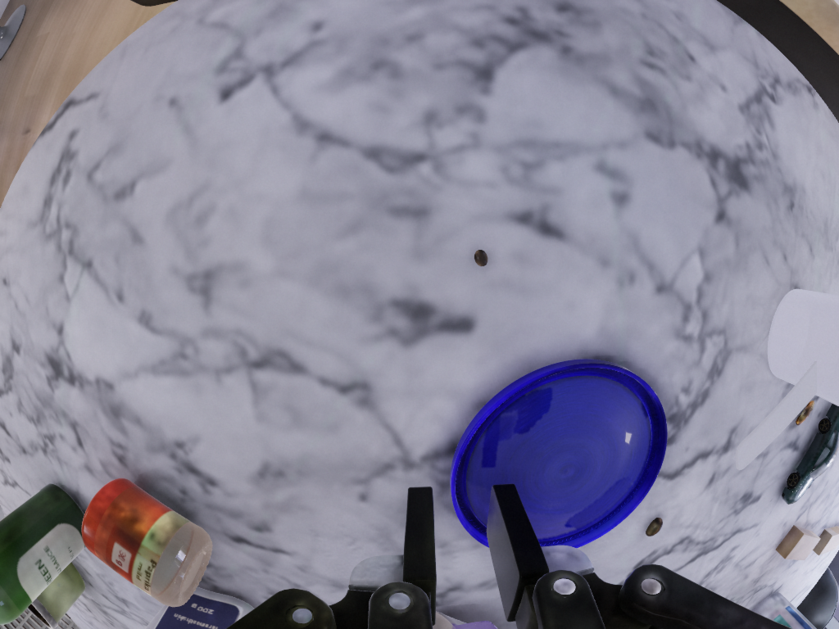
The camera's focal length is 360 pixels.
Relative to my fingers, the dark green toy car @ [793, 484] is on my right.
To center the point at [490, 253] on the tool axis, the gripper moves 9 millimetres right and 76 millimetres up.
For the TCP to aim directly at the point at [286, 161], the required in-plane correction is 55 millimetres left and 106 millimetres up.
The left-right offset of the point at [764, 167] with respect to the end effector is 142 millimetres right.
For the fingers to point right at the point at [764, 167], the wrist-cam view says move up.
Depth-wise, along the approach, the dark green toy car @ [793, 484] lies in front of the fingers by 15 millimetres.
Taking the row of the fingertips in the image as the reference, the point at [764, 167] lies above it.
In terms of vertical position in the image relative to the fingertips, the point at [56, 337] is further up.
